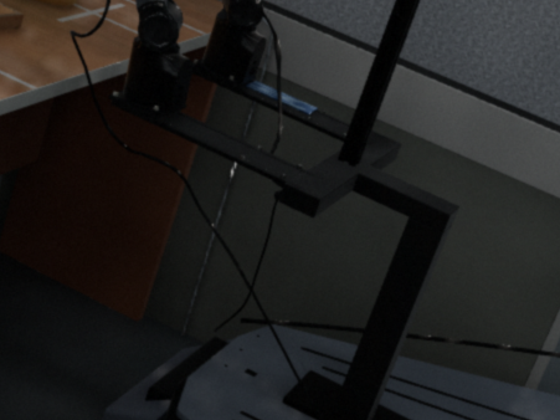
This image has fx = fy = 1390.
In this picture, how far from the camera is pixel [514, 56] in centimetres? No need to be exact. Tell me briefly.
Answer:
Depth: 271 cm.
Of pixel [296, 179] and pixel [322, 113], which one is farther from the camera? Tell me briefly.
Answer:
The more distant is pixel [322, 113].
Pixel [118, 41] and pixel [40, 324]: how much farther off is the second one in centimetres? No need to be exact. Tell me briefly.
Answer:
Something like 54 cm.
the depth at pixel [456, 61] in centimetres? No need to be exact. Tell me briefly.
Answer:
I'd say 275 cm.
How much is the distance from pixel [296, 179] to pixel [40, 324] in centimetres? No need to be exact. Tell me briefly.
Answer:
Somewhere around 106 cm.
